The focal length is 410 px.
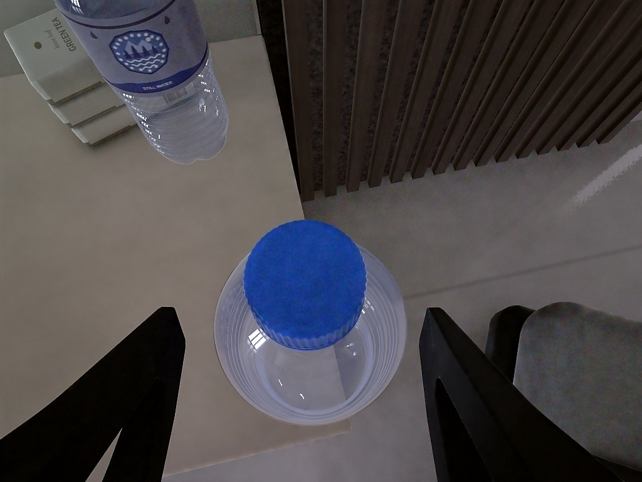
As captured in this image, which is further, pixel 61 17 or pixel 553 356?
pixel 553 356

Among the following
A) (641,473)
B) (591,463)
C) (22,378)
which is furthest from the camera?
(641,473)

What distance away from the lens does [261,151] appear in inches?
13.22

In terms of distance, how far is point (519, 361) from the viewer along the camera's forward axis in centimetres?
41.1

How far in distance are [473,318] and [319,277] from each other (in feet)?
1.746

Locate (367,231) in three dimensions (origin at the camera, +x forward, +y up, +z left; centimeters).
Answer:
(62.0, 1.5, -7.0)

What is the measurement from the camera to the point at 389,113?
19.29 inches

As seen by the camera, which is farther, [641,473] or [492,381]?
[641,473]

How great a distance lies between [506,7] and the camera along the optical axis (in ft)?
1.286

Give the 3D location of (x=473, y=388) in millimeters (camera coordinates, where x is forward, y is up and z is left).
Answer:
(67, -24, -25)

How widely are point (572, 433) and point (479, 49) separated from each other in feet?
1.257

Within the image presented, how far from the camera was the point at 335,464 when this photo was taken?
0.506 meters

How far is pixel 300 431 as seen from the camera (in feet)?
0.852

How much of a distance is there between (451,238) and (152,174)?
1.441 ft

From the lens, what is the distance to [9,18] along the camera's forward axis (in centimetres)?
32.1

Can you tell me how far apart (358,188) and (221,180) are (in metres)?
0.343

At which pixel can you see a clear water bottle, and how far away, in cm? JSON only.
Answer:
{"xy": [170, 80], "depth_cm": 24.0}

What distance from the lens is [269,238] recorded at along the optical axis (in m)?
0.097
